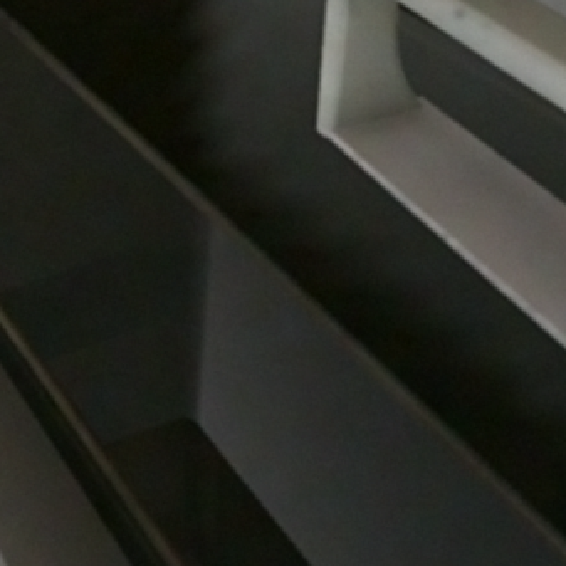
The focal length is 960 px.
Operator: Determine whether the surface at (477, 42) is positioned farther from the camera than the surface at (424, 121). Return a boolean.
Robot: False
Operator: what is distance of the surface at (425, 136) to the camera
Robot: The picture puts the surface at (425, 136) at a depth of 17.1 cm.
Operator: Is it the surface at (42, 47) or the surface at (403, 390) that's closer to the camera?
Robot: When the surface at (42, 47) and the surface at (403, 390) are compared by distance to the camera, the closer is the surface at (403, 390).
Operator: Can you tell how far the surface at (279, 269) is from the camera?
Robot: The camera sees the surface at (279, 269) at a depth of 14.1 cm.
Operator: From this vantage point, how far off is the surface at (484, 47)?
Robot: From where the picture was taken, the surface at (484, 47) is about 12.9 cm away.
